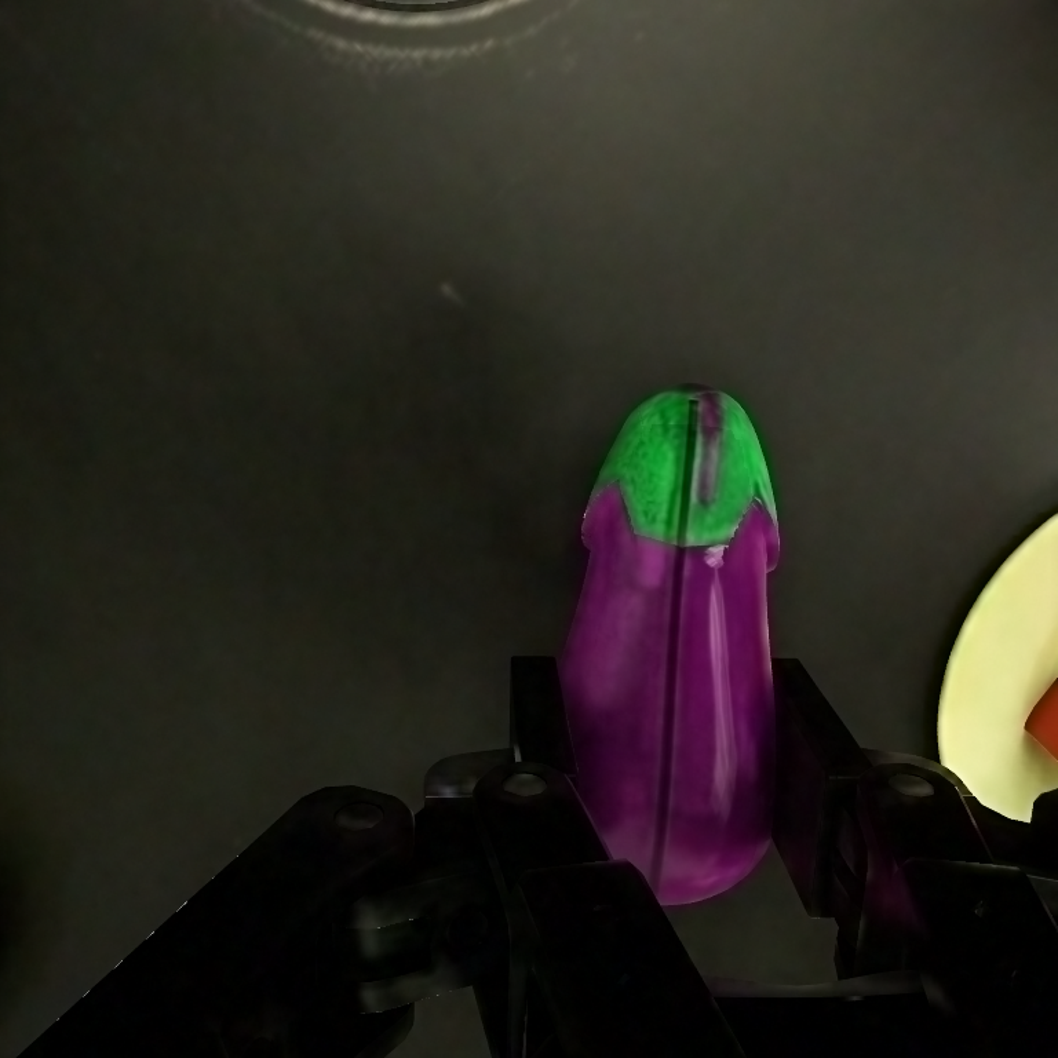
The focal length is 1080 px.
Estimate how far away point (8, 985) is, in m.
0.219
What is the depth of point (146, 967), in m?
0.092
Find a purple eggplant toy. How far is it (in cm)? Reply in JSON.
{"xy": [699, 831], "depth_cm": 14.8}
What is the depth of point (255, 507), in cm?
19.3
